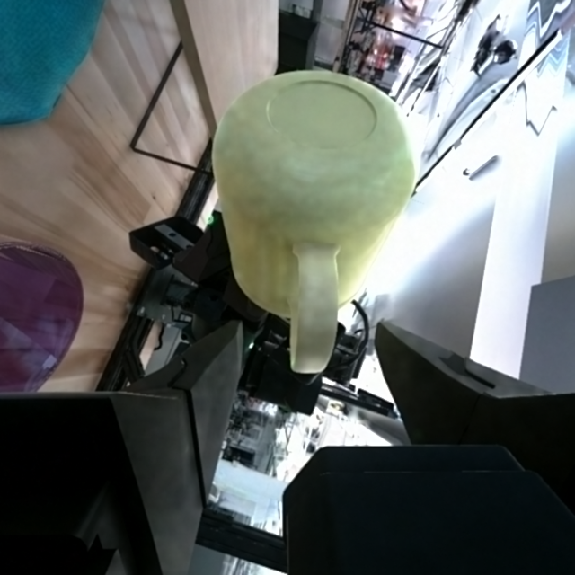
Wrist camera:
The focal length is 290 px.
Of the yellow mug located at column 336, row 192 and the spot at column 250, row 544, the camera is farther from the spot at column 250, row 544.
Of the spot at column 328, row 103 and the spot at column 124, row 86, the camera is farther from the spot at column 124, row 86.
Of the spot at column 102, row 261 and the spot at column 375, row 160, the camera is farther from the spot at column 102, row 261.
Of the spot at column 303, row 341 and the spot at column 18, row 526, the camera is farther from the spot at column 303, row 341.
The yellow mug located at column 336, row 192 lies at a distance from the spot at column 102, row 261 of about 43 centimeters.
